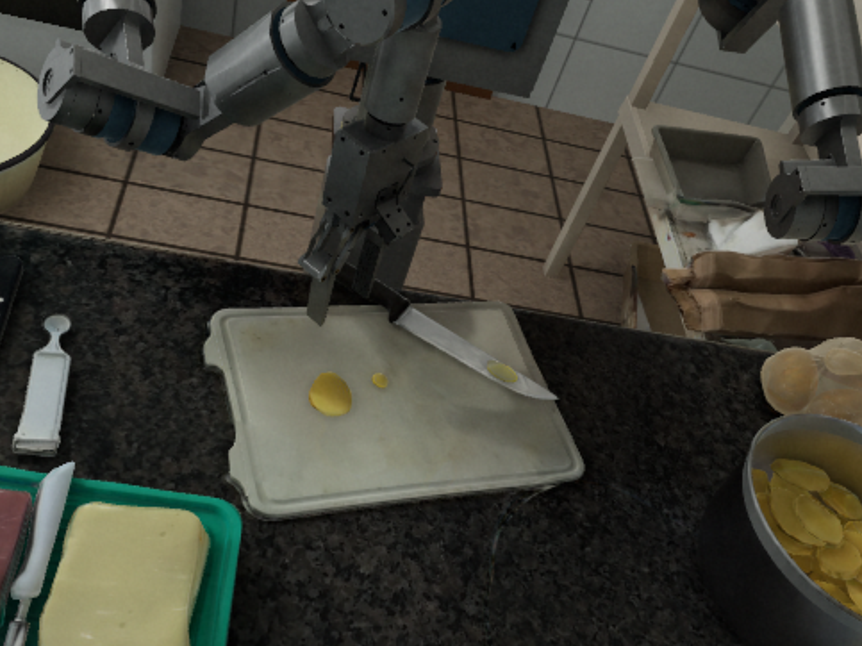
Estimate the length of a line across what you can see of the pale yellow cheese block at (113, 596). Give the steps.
Actual size ≈ 10.4 cm
Endpoints: (51, 584), (192, 611)
Size in the image = √((192 - 51)² + (611 - 584)²) = 144 px
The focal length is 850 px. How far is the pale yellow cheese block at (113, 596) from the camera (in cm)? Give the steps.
Distance = focal length × actual size / size in the image = 850 × 10.4 / 144 = 61.4 cm
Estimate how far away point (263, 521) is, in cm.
79.4
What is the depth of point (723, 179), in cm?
206.0
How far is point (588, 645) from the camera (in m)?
0.797
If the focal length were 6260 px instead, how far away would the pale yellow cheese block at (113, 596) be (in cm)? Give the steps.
Distance = focal length × actual size / size in the image = 6260 × 10.4 / 144 = 452.1 cm
